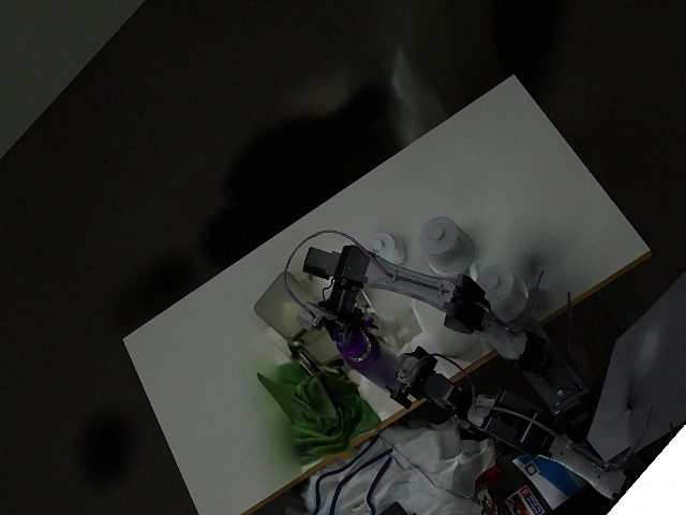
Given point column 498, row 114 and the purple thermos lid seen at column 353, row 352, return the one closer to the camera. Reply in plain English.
The purple thermos lid seen at column 353, row 352, it seems.

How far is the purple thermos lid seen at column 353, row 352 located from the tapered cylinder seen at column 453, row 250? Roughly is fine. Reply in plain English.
Somewhere around 0.4 metres.

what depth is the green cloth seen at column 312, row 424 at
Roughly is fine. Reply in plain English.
The camera is 2.6 metres from the green cloth seen at column 312, row 424.

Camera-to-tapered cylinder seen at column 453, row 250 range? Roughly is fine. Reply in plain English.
Its depth is about 2.5 metres.

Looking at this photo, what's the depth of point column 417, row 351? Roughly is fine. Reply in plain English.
I'd say 2.4 metres.

